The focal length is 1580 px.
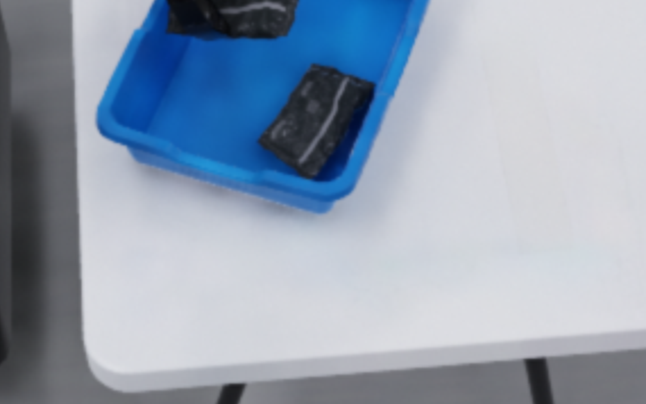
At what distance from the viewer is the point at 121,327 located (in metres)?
1.350

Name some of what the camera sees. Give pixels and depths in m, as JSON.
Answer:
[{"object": "black packet", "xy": [300, 130], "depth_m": 1.435}]

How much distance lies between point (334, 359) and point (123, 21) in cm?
41.7

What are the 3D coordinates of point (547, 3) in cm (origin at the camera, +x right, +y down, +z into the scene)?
(21.6, -19.1, 154.9)

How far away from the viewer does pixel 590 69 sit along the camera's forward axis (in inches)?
59.29

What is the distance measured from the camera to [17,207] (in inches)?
90.67

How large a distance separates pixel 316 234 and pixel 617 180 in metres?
0.276

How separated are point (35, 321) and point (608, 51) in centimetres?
100.8

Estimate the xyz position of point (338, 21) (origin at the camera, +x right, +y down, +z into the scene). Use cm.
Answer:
(1.5, -17.4, 153.2)

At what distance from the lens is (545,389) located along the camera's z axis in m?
1.838

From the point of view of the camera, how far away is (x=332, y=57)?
1508 mm

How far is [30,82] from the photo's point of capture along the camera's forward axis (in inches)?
95.58

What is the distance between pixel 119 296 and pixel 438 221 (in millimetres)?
291

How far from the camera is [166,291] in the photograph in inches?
53.94

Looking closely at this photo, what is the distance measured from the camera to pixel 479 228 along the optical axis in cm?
140.9
